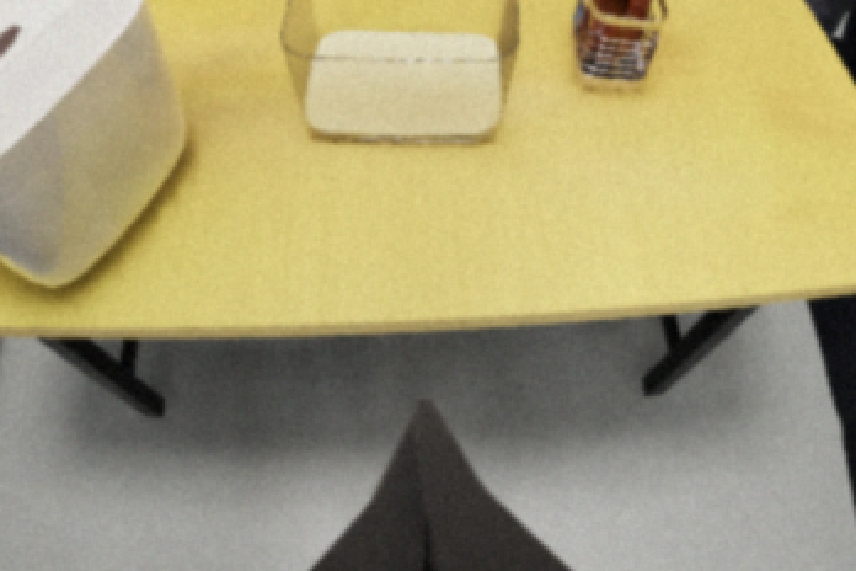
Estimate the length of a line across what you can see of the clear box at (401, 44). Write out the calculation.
True size ≈ 20.9 cm
Edges: (281, 44), (518, 44)
Size in pixels = 518 - 281 = 237 px
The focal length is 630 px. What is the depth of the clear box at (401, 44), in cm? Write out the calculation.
Distance from the camera = focal length · true size / size in pixels = 630 · 20.9 / 237 = 55.6 cm
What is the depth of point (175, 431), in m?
1.14
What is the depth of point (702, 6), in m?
0.72
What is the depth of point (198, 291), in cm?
50.0
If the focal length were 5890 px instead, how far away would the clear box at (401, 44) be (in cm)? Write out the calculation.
Distance from the camera = focal length · true size / size in pixels = 5890 · 20.9 / 237 = 519.4 cm
